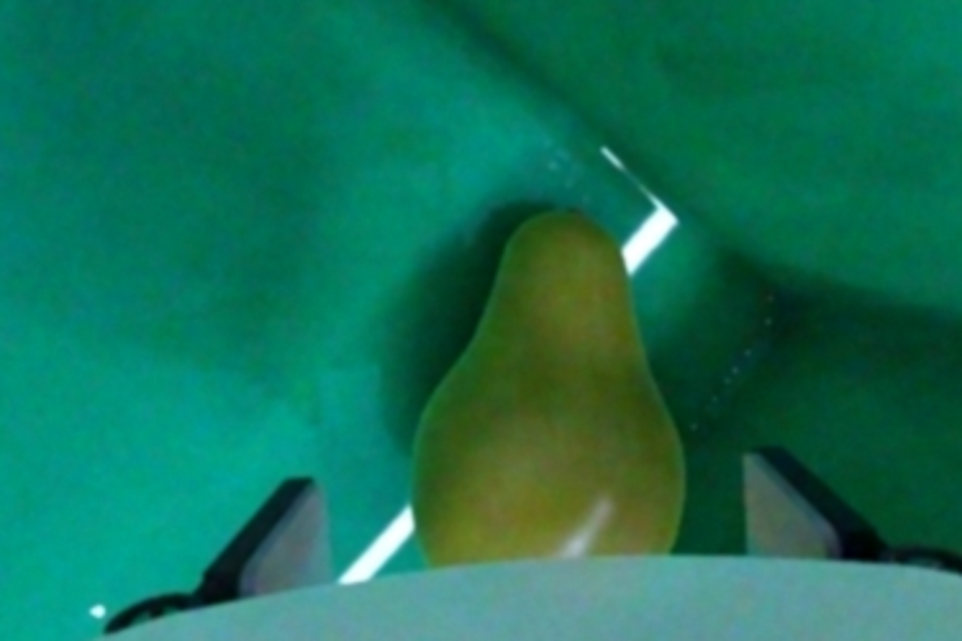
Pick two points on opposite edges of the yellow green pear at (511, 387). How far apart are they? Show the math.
Real size ≈ 5.0 cm
Opposite edges: (433, 392), (653, 380)
Apparent size = √((653 − 433)² + (392 − 380)²) = 220 px
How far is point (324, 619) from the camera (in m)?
0.066
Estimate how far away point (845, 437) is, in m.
0.186
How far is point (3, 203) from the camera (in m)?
0.161
